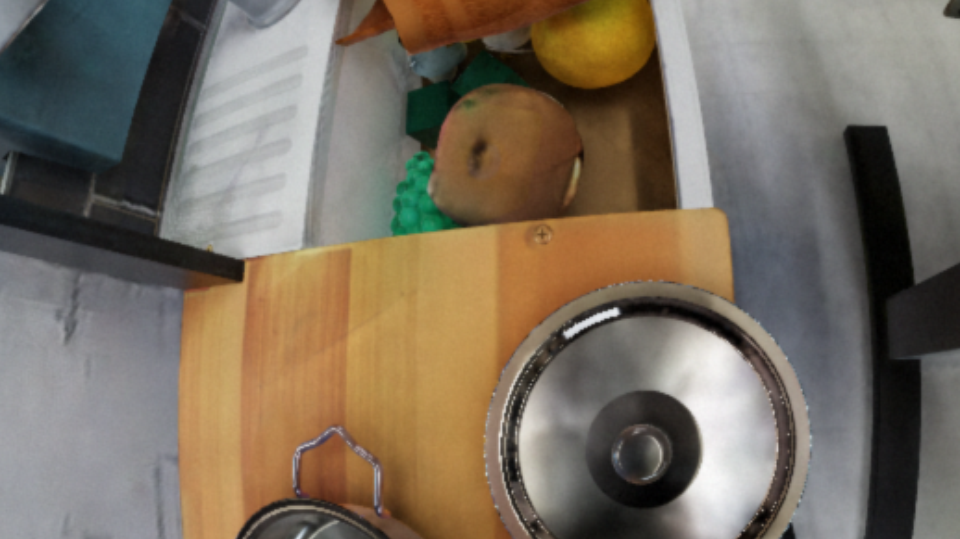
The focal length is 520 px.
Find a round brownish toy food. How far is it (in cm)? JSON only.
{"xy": [484, 141], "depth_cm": 22.7}
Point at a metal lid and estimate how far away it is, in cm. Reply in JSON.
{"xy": [621, 438], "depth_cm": 13.7}
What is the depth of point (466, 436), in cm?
17.2
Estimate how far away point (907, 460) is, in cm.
52.5
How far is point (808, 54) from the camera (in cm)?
65.7
